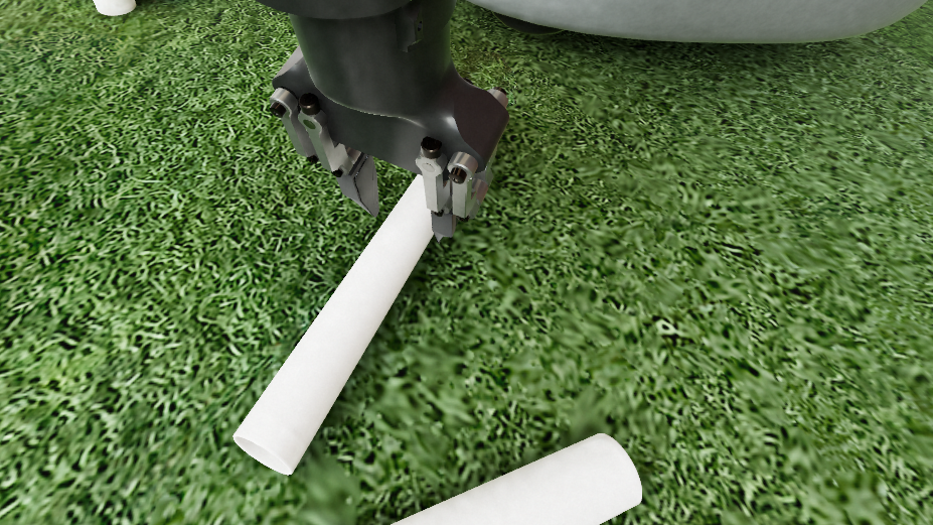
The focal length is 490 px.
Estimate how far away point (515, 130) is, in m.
0.403
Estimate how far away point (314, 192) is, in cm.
33.7
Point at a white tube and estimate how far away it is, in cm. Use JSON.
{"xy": [281, 436], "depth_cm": 19.9}
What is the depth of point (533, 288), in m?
0.294
